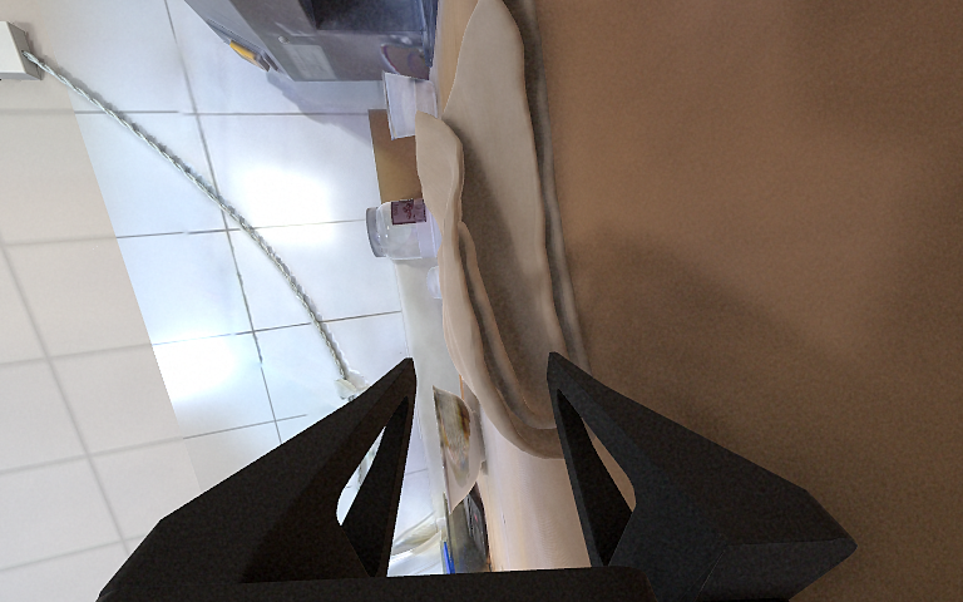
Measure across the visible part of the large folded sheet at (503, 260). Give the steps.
Actual size ~ 23.8 cm
Opposite edges: (467, 25), (533, 456)
Apparent size = sqrt((533 - 467)**2 + (456 - 25)**2) = 436 px
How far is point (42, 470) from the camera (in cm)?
67.2
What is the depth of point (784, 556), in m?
0.039
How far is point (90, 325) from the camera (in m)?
0.646
